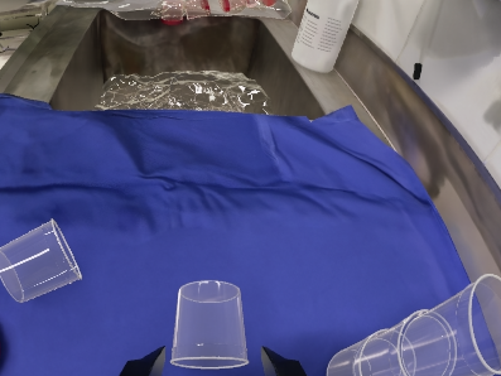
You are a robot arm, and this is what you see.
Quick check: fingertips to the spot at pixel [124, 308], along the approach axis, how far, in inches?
Approximately 2.0 in

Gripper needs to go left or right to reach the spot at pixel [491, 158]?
Right

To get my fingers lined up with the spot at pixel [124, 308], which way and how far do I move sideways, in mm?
Left by 67 mm

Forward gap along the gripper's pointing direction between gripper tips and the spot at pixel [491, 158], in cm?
Approximately 6.1 cm

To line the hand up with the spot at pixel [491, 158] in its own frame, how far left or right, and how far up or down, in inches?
Right by 11.8 in / up by 4.9 in

